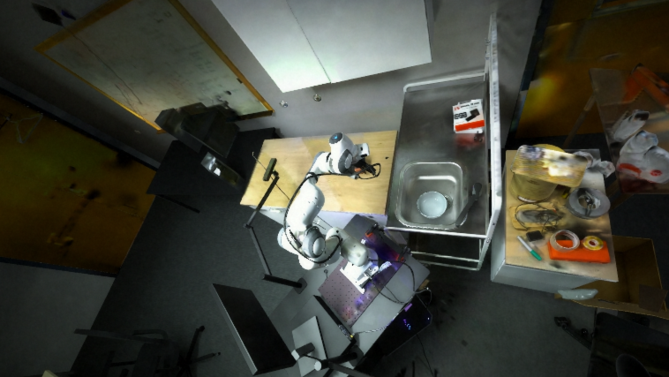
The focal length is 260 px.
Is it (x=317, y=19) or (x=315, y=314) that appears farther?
(x=315, y=314)

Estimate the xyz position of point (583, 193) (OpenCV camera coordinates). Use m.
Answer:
(1.172, 0.025, 1.216)

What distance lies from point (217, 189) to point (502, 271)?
250.0 centimetres

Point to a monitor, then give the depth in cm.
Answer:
(251, 318), 127.9 cm

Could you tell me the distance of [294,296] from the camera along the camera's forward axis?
1716 mm

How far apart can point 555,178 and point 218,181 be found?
2.67 metres

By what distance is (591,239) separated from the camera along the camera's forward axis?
1.13 m

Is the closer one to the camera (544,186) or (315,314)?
(544,186)

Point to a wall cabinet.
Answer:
(281,58)

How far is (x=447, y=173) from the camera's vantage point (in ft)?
5.60

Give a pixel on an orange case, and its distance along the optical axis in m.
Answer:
[589,256], 1.128 m

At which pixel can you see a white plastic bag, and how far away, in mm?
(654, 158), 1163 mm

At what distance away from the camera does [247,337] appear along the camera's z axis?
1.13 meters

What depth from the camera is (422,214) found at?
161.5cm

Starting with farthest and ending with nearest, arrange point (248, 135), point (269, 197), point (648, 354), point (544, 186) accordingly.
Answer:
point (248, 135) → point (269, 197) → point (648, 354) → point (544, 186)

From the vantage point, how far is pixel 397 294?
1.47 metres

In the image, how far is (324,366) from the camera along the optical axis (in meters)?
1.07

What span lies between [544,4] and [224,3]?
1.63 m

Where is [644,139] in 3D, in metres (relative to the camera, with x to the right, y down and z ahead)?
(1.457, -0.228, 1.215)

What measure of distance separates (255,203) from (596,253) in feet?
6.70

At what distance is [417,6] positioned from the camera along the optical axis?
115.9cm
